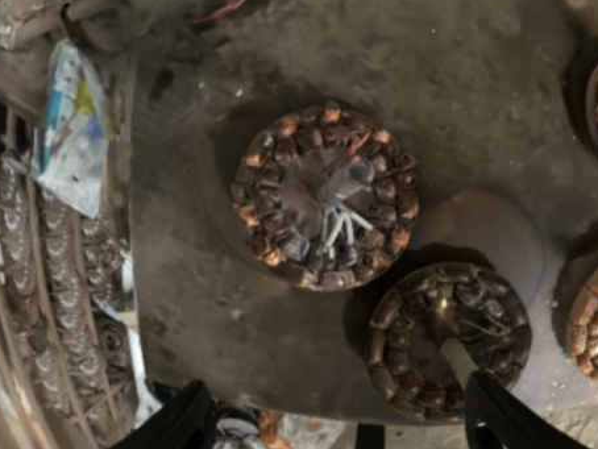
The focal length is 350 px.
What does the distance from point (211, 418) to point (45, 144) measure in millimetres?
806

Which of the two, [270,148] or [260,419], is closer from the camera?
[270,148]

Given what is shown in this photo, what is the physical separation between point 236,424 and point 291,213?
1.074m

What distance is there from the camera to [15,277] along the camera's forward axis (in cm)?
75.2

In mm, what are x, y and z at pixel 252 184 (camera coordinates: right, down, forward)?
(-35, -29, 257)

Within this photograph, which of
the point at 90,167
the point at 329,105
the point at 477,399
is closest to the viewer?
the point at 477,399

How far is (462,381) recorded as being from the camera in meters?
0.176

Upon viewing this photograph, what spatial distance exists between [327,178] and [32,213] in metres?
0.838

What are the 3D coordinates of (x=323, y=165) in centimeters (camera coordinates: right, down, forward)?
(1.8, -4.5, 26.2)

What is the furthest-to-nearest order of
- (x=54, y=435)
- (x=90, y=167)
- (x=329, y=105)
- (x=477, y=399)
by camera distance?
1. (x=54, y=435)
2. (x=90, y=167)
3. (x=329, y=105)
4. (x=477, y=399)

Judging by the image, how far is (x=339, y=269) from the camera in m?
0.260

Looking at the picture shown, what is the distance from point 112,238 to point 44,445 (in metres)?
0.709

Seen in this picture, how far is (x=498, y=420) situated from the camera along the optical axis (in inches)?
2.55

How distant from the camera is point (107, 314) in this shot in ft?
3.673

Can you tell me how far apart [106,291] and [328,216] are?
1116mm

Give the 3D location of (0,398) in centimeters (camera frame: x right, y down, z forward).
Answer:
(-80.2, 48.2, 62.6)

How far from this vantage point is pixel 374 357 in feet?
0.890

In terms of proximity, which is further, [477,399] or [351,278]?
[351,278]

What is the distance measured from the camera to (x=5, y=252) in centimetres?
79.3

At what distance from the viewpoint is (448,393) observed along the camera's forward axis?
0.842 ft

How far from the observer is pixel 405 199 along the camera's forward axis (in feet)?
0.850

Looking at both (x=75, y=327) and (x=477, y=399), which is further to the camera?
(x=75, y=327)

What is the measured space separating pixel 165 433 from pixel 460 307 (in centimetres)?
25.5
